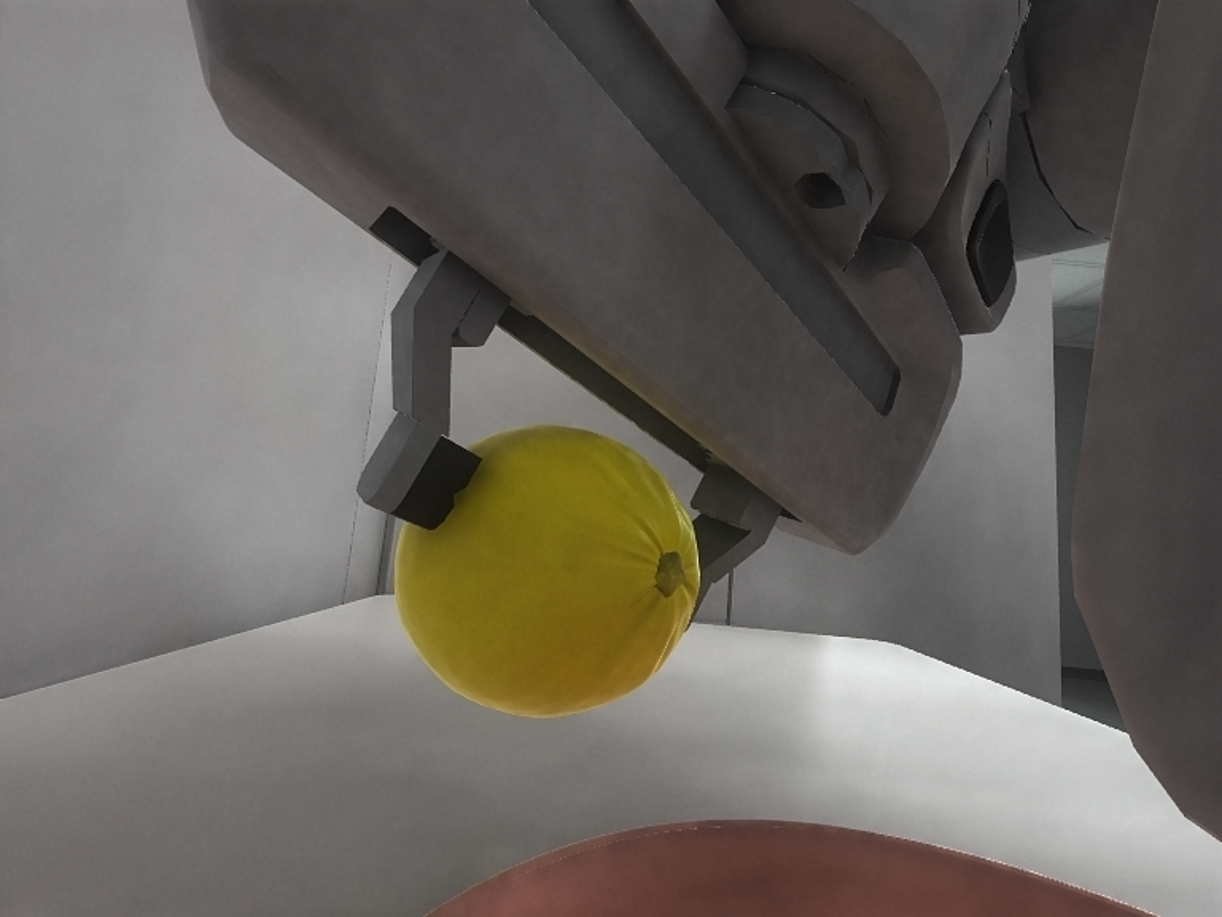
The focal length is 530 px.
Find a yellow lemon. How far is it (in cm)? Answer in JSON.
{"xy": [516, 567], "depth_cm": 9.3}
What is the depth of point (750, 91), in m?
0.11
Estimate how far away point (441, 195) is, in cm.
8.5
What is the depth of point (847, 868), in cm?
12.8
